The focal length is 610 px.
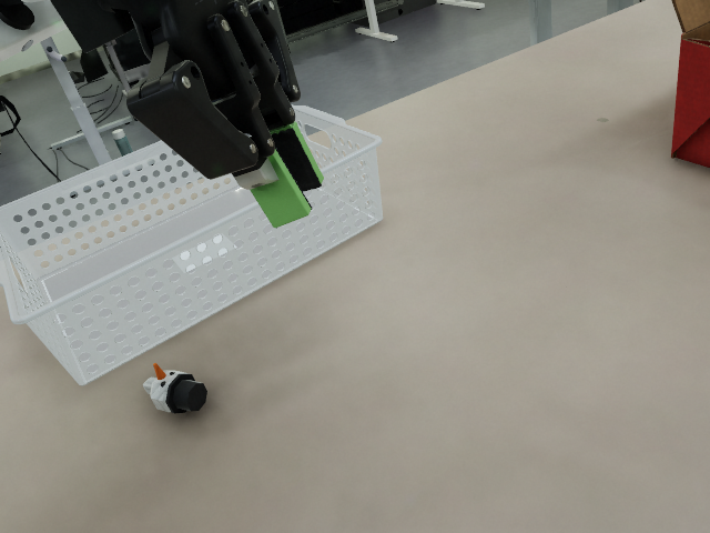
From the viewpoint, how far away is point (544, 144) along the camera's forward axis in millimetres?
573

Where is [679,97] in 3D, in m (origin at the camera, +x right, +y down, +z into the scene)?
(0.249, -0.130, 0.471)

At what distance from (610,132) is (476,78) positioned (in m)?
0.238

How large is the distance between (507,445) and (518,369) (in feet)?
0.178

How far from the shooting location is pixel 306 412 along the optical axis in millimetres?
362

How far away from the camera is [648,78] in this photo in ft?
2.116

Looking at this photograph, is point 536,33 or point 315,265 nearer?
point 315,265

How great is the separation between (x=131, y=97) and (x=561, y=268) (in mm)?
296

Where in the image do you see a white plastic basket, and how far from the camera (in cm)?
[68, 301], 38.4 cm

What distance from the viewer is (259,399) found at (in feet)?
1.244

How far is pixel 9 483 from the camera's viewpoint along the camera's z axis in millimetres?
366

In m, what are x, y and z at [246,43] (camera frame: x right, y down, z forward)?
(-0.054, -0.111, 0.307)

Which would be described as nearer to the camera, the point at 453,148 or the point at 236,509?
the point at 236,509

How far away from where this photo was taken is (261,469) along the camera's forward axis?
0.335 metres

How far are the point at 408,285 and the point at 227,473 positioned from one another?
0.591 ft

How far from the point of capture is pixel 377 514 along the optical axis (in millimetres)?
297

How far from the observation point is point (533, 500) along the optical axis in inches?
11.27
